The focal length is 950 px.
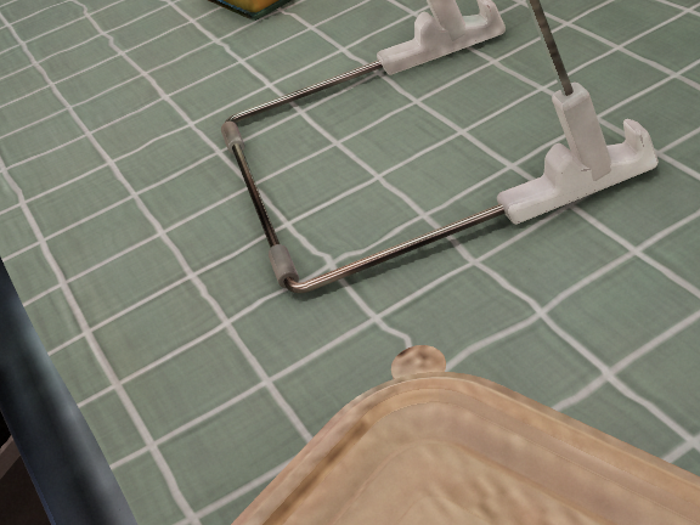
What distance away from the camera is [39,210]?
47.2cm

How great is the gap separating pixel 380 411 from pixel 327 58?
313 mm

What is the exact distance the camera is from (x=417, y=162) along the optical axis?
1.420ft

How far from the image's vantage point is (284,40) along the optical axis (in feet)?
1.81

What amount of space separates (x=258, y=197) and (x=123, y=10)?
27.4cm

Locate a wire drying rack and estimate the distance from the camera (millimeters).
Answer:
[563, 170], 374 millimeters

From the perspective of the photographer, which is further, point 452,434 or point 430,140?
point 430,140

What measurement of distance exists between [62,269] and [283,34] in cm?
20.6

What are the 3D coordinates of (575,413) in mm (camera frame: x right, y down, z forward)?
(74, 50, 309)

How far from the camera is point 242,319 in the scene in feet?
1.25

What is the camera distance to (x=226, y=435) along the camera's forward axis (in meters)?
0.34

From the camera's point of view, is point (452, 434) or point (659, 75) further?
point (659, 75)

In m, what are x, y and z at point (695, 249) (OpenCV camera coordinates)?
(0.129, -0.005, 0.351)

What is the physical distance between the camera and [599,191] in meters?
0.39

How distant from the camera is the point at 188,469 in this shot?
32.8 centimetres

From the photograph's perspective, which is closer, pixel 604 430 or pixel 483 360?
pixel 604 430

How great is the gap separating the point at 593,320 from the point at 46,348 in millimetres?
221

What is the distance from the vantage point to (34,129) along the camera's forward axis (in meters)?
0.54
